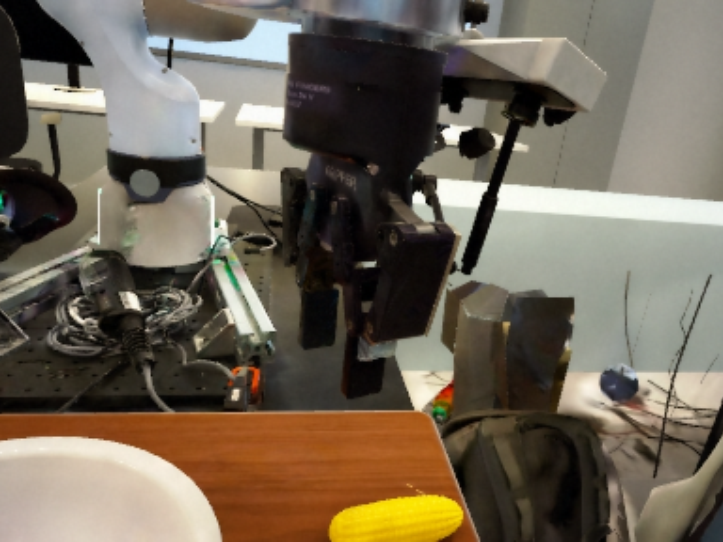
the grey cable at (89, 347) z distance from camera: 0.60 m
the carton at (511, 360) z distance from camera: 1.25 m
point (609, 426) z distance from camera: 1.82 m
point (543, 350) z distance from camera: 1.30 m
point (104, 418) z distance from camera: 0.46 m
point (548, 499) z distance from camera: 1.08 m
